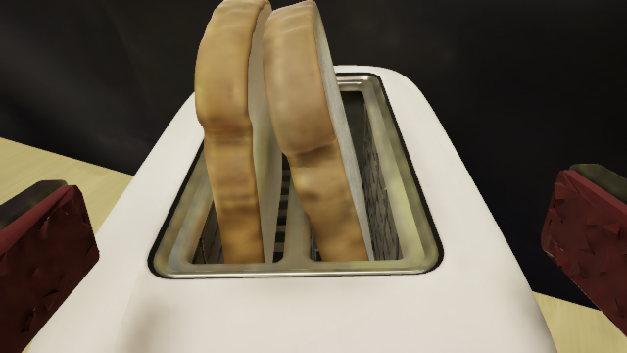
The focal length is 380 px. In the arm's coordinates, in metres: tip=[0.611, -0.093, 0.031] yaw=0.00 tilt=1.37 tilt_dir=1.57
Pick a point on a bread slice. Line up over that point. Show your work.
Bread slice: pixel (321, 164)
Spot straight below the gripper: (320, 319)
Gap right in the picture ≈ 0.001 m
Gap up in the picture ≈ 0.044 m
Picture right, in the arm's axes = (cos(yaw), sin(yaw)) = (cos(0.00), sin(0.00)) = (1.000, 0.000)
Picture up, in the arm's axes = (-sin(yaw), cos(yaw)) = (0.000, 1.000)
Move = gap right · picture right + gap up · picture up = 0.001 · (1.000, 0.000) + 0.044 · (0.000, 1.000) = (0.001, 0.044) m
Target = tip + move = (0.611, -0.093) + (0.001, 0.044) = (0.612, -0.049) m
Distance to move = √(0.001² + 0.044²) = 0.044 m
Lined up already (within 0.02 m)? 0.044 ≥ 0.02, so no
